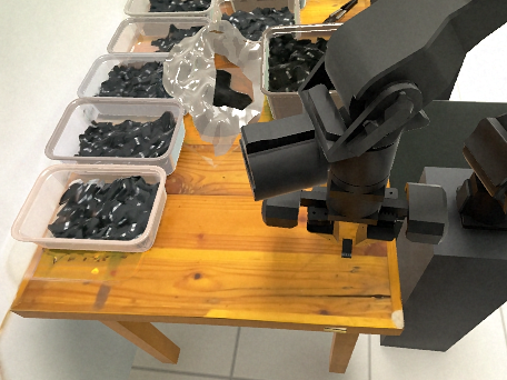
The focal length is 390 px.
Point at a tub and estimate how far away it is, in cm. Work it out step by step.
Pixel: (46, 212)
Edges: (23, 204), (163, 209)
Span in the image = √((163 - 23)² + (209 - 204)²) = 140 px
True span ≈ 17.8 cm
Depth = focal length × true span / span in the image = 390 × 17.8 / 140 = 49.6 cm
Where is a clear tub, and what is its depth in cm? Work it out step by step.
Pixel: (232, 3)
Edges: (213, 7), (299, 7)
Span in the image = 299 - 213 = 86 px
True span ≈ 16.2 cm
Depth = focal length × true span / span in the image = 390 × 16.2 / 86 = 73.5 cm
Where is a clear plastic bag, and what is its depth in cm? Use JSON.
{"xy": [185, 82], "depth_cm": 60.1}
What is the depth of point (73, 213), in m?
0.54
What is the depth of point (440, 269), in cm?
52.5
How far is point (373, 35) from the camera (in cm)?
25.3
